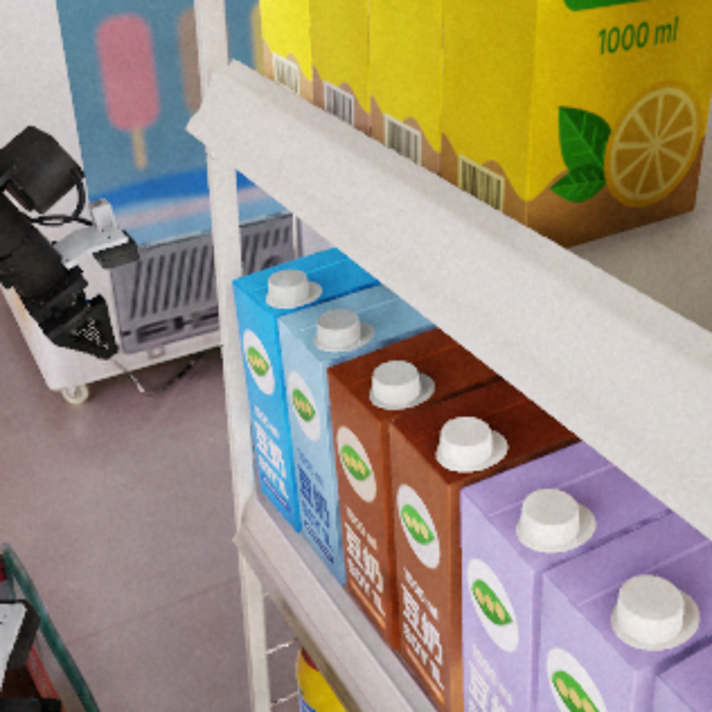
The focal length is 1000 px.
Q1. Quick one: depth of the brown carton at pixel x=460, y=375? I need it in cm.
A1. 56.7

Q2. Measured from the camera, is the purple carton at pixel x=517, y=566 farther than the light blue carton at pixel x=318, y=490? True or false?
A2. false

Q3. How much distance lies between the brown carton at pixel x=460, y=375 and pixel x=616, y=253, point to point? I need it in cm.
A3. 18.1

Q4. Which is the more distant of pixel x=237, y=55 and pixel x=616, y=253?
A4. pixel x=237, y=55

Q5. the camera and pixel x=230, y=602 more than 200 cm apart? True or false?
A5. false

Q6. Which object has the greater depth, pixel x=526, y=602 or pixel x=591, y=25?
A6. pixel x=526, y=602

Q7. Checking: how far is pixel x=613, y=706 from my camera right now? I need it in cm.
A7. 41.6

